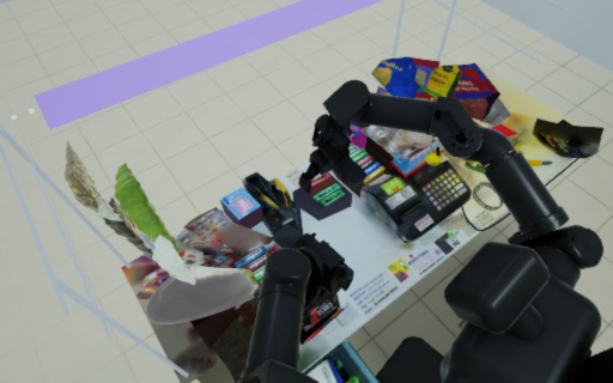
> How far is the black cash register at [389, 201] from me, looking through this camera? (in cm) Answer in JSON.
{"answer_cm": 115.3}
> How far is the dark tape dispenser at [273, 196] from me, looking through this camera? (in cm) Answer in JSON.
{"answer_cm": 122.6}
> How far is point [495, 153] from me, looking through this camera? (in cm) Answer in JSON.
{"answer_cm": 86.0}
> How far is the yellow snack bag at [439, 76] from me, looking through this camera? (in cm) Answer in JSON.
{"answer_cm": 105.9}
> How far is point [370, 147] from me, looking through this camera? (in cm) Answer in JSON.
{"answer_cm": 128.4}
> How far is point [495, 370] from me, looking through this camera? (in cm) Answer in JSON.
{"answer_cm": 65.9}
